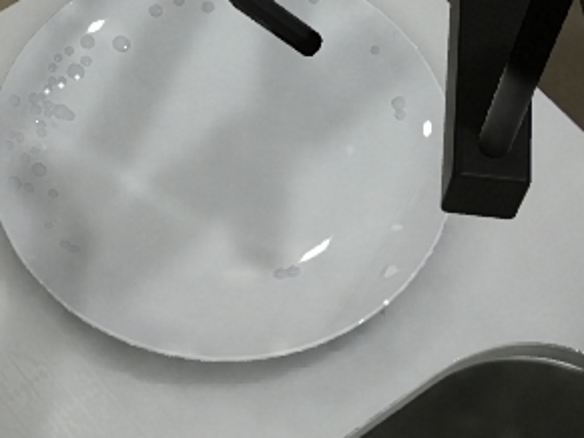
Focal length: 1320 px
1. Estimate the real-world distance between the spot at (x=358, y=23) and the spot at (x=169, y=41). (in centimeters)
Approx. 11.7 cm.
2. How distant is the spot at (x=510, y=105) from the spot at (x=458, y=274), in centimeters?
Approx. 45.6 cm.
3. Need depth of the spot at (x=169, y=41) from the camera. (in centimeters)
Approx. 81.2 cm.
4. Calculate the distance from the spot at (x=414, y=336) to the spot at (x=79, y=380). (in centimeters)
Approx. 18.7 cm.
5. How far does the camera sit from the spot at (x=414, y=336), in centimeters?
Approx. 74.1 cm.
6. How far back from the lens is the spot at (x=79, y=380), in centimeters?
Approx. 71.5 cm.
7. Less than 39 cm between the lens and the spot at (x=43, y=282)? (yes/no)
No.
